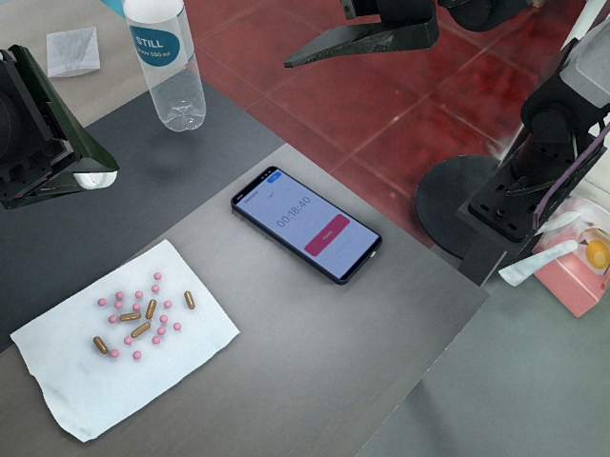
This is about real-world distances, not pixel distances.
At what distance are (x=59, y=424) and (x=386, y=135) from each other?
1.42 m

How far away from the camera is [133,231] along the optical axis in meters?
0.56

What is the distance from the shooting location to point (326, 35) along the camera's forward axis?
0.45 m

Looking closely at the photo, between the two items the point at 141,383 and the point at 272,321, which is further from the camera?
the point at 272,321

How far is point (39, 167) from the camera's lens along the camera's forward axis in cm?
36.9

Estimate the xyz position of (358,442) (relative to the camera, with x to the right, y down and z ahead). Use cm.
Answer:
(4.8, 18.9, 44.4)

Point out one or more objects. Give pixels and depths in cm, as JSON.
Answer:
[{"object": "clear water bottle", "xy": [174, 100], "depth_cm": 58.7}, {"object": "zip bag", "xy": [80, 49], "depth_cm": 70.9}, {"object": "phone", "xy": [289, 197], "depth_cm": 57.4}, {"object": "white napkin", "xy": [77, 386], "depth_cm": 46.2}]

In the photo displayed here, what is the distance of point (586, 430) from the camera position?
1185 mm

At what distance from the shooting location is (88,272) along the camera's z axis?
528 mm

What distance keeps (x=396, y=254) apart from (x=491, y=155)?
1.24 m

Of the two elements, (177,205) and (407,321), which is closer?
(407,321)

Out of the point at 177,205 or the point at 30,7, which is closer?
the point at 177,205

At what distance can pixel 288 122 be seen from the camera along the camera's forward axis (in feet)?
5.61

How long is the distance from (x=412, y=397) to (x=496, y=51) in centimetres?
139.2

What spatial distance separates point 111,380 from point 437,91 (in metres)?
1.62

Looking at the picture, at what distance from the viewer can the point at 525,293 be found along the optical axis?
1377 mm

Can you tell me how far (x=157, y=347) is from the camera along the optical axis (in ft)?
1.59

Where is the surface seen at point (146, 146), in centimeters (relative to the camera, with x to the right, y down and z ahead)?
(-19.8, -10.3, 62.6)
